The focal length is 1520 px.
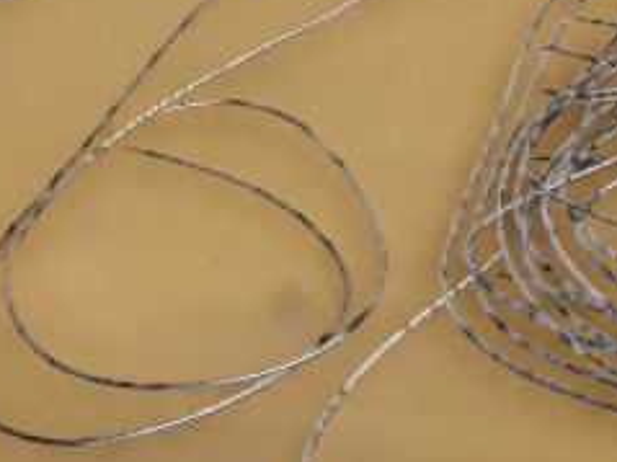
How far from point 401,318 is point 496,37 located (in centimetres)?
5.2

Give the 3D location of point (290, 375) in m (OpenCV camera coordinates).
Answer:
(-0.002, 0.015, 0.164)

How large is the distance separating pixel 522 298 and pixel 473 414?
0.055ft

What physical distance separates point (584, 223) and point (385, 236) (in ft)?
0.075

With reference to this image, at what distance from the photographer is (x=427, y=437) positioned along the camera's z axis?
0.504 feet

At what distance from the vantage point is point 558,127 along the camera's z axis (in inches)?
7.29

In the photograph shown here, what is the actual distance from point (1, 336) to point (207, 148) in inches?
1.47

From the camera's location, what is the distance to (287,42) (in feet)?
0.690

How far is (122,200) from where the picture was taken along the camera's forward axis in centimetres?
19.2

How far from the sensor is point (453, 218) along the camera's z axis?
6.97 inches

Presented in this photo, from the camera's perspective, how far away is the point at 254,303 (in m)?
0.173

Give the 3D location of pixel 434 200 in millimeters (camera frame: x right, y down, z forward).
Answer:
(15, -4, 180)

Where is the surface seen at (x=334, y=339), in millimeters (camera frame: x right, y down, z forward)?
(3, 11, 161)

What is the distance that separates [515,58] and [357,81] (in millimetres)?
21

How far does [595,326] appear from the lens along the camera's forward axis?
16.0 centimetres

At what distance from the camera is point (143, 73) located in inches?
8.17

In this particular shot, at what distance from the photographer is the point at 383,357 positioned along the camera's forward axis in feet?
0.535
